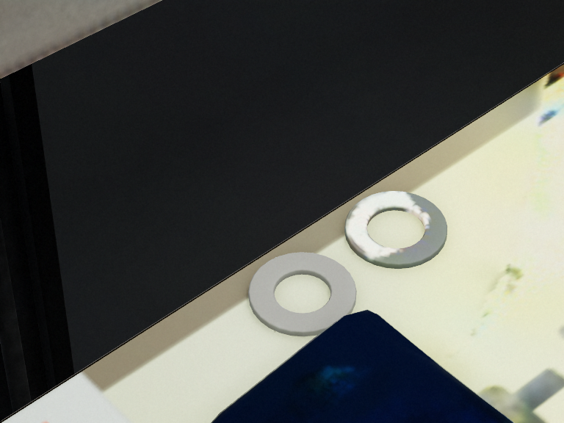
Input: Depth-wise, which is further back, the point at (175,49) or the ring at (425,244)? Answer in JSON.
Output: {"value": "point at (175,49)"}
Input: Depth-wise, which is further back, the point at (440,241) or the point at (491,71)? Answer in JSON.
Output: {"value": "point at (491,71)"}
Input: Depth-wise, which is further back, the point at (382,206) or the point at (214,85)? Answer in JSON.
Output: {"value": "point at (214,85)"}
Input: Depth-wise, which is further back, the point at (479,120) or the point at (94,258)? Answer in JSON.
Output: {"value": "point at (94,258)"}
